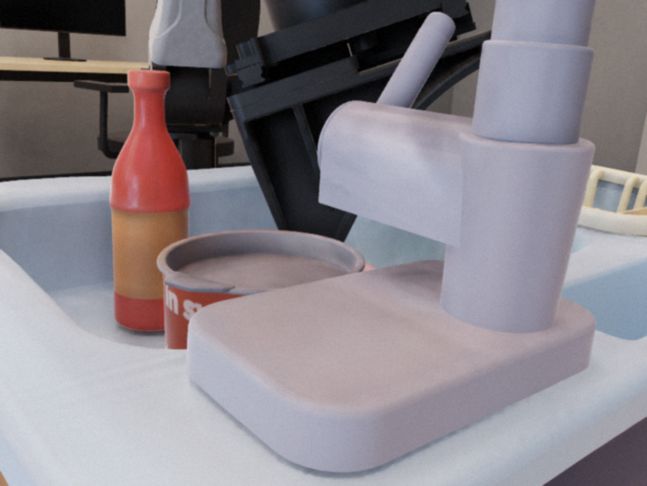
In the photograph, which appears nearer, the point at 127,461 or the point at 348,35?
the point at 127,461

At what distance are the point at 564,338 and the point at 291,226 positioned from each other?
151 millimetres

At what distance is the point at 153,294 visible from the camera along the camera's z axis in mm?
277

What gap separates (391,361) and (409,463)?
0.060 ft

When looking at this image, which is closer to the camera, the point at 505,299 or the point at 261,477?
the point at 261,477

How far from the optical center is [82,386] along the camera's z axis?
5.08 inches

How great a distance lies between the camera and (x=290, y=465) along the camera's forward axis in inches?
4.26

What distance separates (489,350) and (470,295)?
0.015 m

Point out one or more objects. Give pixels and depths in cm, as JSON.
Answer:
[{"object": "red bottle", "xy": [150, 175], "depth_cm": 26.4}, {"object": "gray faucet spout", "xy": [538, 46], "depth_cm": 12.5}, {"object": "gray faucet knob", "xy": [414, 57], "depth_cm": 17.6}]

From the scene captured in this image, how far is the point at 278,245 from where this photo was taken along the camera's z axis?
0.240m

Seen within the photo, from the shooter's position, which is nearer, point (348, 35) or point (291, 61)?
point (348, 35)

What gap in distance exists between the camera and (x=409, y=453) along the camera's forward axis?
11.3 cm

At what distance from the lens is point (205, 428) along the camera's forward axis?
0.118 meters

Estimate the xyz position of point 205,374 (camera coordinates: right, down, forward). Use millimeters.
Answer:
(-23, 25, 125)

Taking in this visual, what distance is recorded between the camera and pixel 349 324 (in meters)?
0.136

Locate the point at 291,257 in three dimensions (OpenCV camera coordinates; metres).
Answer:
(-0.012, 0.005, 0.239)

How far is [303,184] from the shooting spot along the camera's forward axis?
26.7cm

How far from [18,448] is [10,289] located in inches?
2.94
